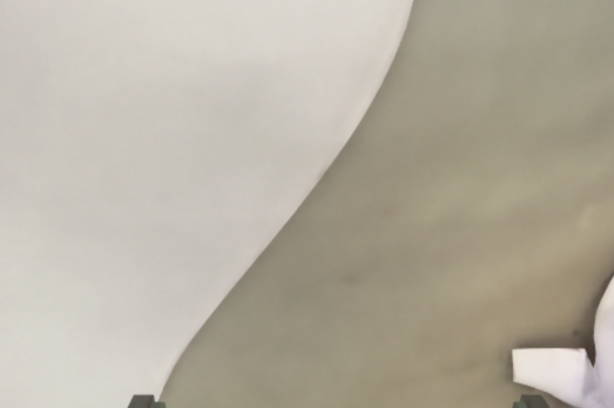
side-to-side offset of the surface at column 166, row 331 from fingertips
In inches, please. No need to be exact.

left by 3

move needed by the fingertips to reach the surface at column 553, row 191, gripper frame
In inches, please. No need to be exact.

right by 4, then up by 1, then forward by 4

In the wrist view, how should the gripper be shifted to sit in line with the surface at column 456, row 217, in inches? No need to be exact.

right by 2, then up by 0

